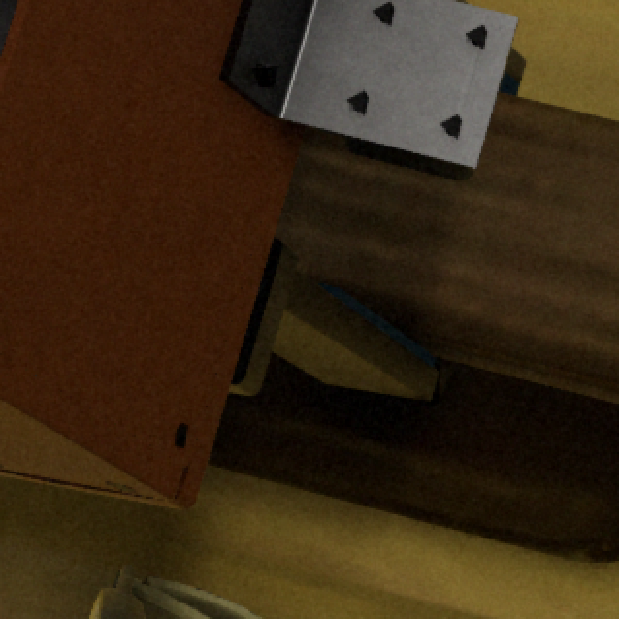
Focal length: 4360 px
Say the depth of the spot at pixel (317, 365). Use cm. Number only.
80.2

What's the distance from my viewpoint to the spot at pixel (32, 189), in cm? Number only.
66.7

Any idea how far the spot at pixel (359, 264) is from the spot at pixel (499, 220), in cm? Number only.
2.7

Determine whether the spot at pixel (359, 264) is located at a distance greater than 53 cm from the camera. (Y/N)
Y

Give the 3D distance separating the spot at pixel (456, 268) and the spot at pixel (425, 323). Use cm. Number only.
1.2

